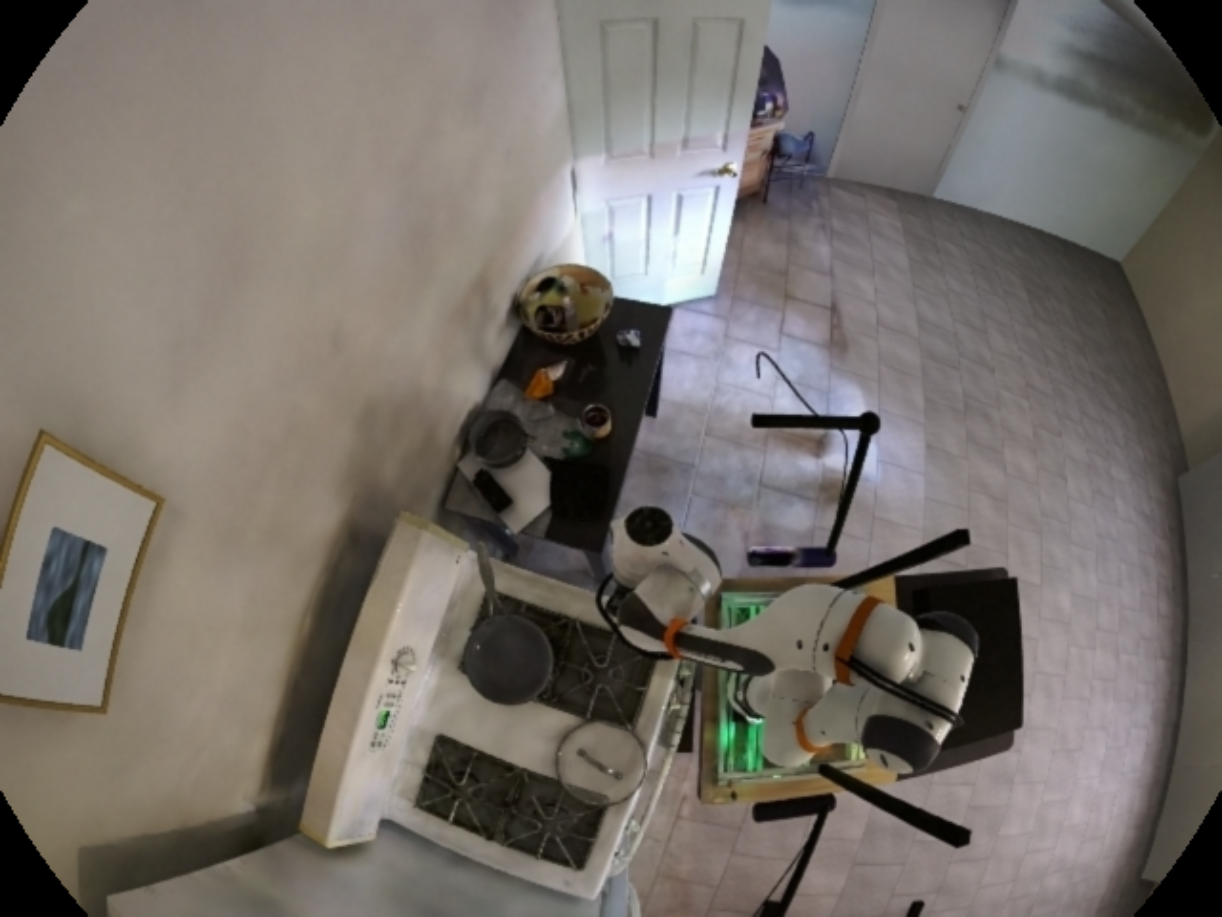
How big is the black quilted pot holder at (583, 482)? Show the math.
Physical size ≈ 17.2 cm
Edge pixels: (569, 519), (578, 462)
Apparent size = sqrt((578 - 569)^2 + (519 - 462)^2) = 58 px
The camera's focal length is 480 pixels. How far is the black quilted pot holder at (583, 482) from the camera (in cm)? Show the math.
Depth = focal length * physical size / apparent size = 480 * 17.2 / 58 = 142.3 cm
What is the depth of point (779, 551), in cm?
122.7
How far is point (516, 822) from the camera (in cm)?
90.3
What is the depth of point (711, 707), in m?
1.085
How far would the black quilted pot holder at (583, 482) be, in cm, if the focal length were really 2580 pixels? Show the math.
Depth = focal length * physical size / apparent size = 2580 * 17.2 / 58 = 765.1 cm
